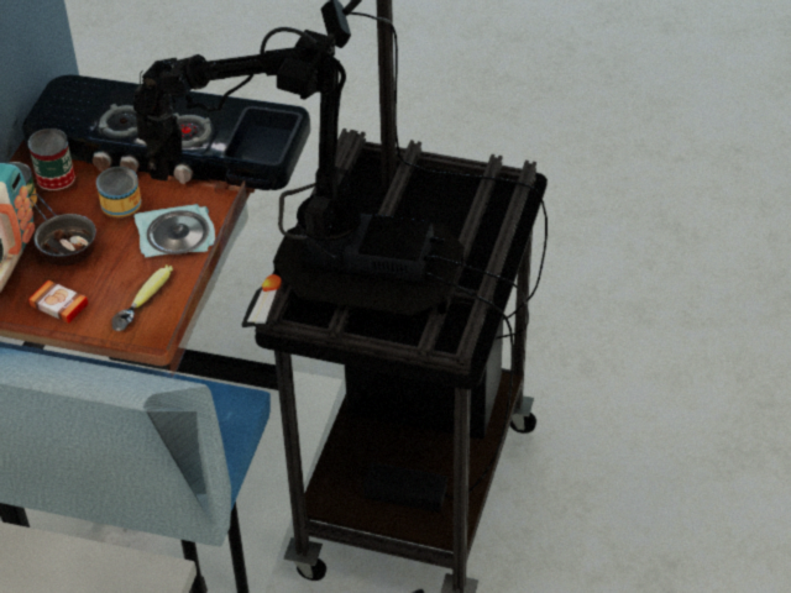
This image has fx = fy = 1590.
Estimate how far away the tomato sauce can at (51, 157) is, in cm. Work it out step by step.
True span ≈ 9.9 cm
Opposite edges: (44, 129), (59, 188)
Apparent span = √((59 − 44)² + (188 − 129)²) = 61 px
Distance from the camera = focal length × true span / apparent span = 1590 × 9.9 / 61 = 258.0 cm
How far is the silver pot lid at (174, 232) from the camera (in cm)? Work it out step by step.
True span ≈ 9.8 cm
Opposite edges: (147, 232), (208, 232)
Apparent span = 208 − 147 = 61 px
Distance from the camera = focal length × true span / apparent span = 1590 × 9.8 / 61 = 255.4 cm
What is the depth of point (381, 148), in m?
2.633
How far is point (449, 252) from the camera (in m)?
2.468
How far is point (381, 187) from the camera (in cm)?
268.8
